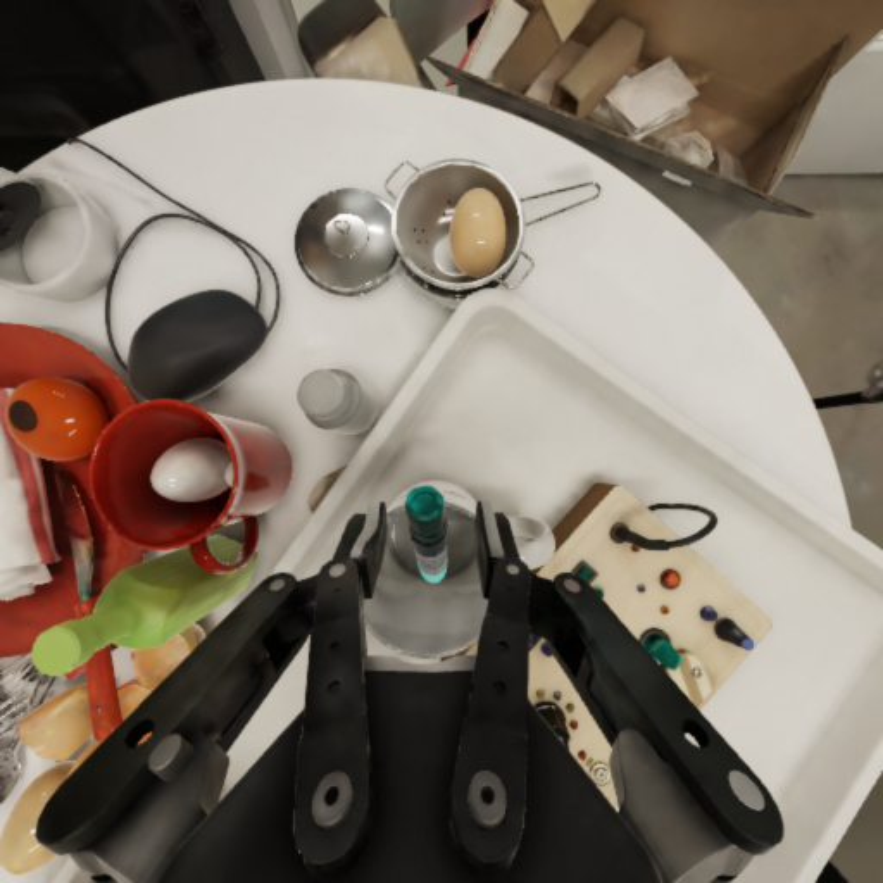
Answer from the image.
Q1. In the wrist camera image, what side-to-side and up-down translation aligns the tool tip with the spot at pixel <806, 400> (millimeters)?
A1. right 313; up 14

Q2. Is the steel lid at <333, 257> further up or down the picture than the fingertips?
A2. up

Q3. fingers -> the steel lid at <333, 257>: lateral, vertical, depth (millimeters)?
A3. left 84; up 122; forward 176

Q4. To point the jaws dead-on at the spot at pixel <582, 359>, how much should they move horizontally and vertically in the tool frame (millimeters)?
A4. right 110; up 51

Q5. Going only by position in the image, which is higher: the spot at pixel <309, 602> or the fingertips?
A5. the fingertips

